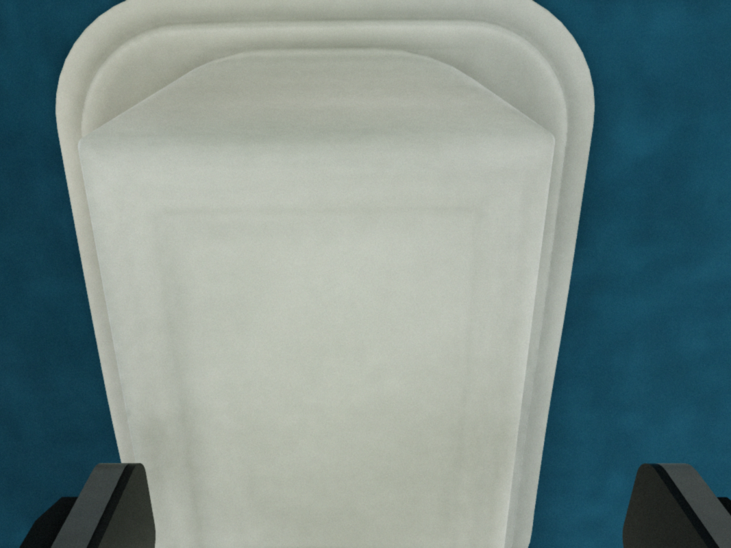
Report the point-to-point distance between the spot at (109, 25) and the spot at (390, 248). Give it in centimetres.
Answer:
8.4 centimetres
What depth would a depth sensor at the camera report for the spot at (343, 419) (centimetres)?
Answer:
11.6 centimetres
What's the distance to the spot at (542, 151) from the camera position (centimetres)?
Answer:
9.7 centimetres
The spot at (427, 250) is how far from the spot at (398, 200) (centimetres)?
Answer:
1.0 centimetres
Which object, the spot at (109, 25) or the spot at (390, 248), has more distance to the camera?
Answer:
the spot at (109, 25)
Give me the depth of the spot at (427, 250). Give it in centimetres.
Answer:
10.3 centimetres
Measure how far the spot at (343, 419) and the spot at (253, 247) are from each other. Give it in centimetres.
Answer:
3.9 centimetres
